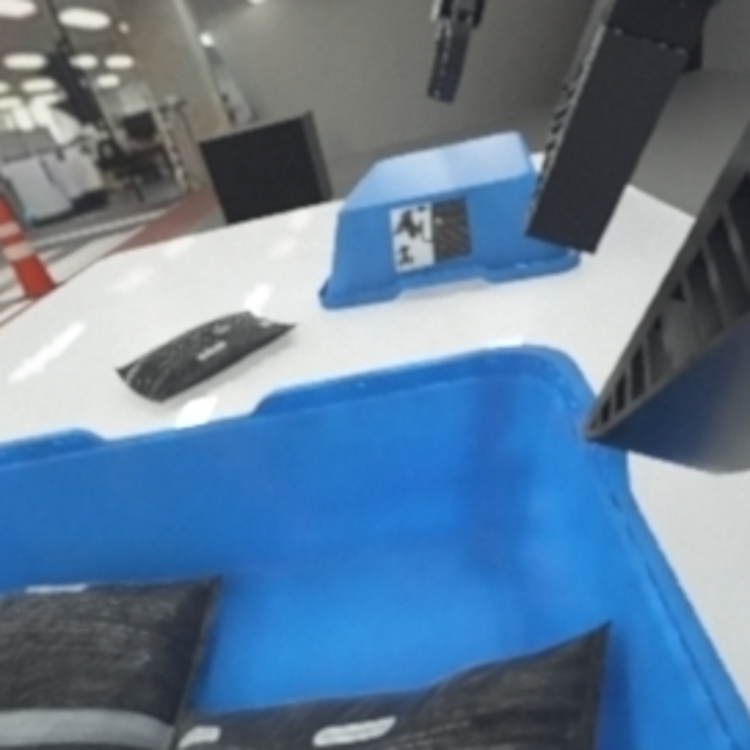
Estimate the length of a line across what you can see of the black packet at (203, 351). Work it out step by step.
Physical span ≈ 12.3 cm
Endpoints: (129, 391), (267, 317)
Span in the image = √((267 - 129)² + (391 - 317)²) = 157 px
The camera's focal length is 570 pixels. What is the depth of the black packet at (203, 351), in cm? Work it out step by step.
Distance from the camera = focal length × physical span / span in the image = 570 × 12.3 / 157 = 44.7 cm
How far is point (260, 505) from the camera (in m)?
0.239
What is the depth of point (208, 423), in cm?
23.7
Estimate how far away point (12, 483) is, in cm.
24.6
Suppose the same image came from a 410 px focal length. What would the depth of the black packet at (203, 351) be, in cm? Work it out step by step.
Distance from the camera = focal length × physical span / span in the image = 410 × 12.3 / 157 = 32.1 cm
